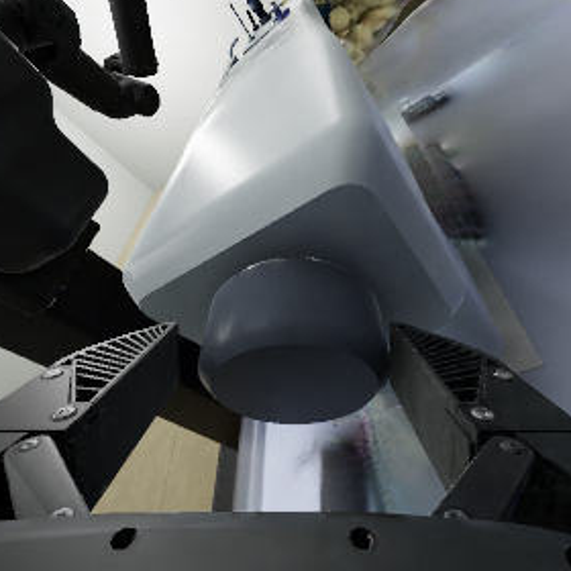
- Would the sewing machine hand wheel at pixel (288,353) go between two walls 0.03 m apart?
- no
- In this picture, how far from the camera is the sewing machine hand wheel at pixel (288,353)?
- approx. 4.7 in
